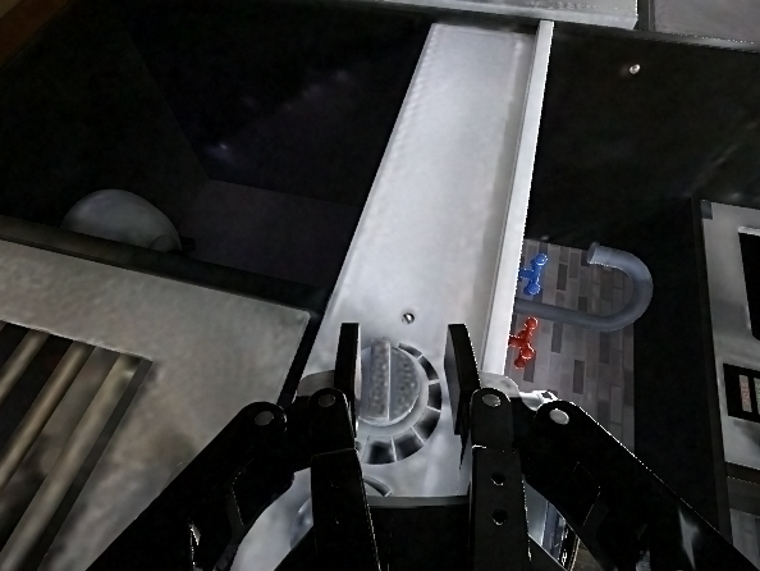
The faucet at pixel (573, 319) lies at roughly 44.7 cm from the camera.
The red tap handle at pixel (518, 342) sits 30.9 cm from the gripper's fingertips.
Measured from the fingertips, pixel (277, 343) is 9.8 cm away.
Weighing pixel (86, 426) against the blue tap handle at pixel (525, 273), the one closer to the hand is pixel (86, 426).
For alignment with the faucet, the direction of travel is right.
In the gripper's forward direction, the gap from the tips to pixel (32, 257) measures 11.4 cm.
